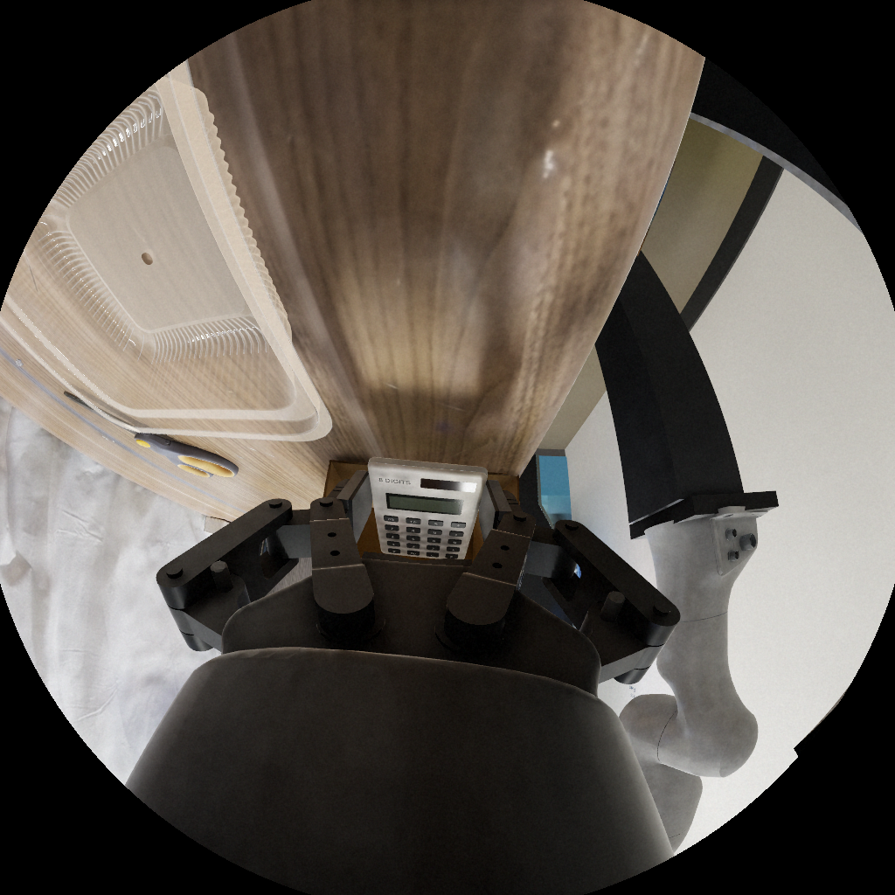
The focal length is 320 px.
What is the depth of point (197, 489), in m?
0.41
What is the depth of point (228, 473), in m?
0.29
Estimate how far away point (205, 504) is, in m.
0.54
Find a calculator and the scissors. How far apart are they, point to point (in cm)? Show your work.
Calculator: at (430, 515), depth: about 16.5 cm
Scissors: at (181, 453), depth: about 22.9 cm
Difference across the image: about 24.1 cm
Depth difference = 22.9 - 16.5 = 6.4 cm
Straight-line distance = sqrt(difference across the image^2 + depth difference^2) = sqrt(24.1^2 + 6.4^2) = 24.9 cm
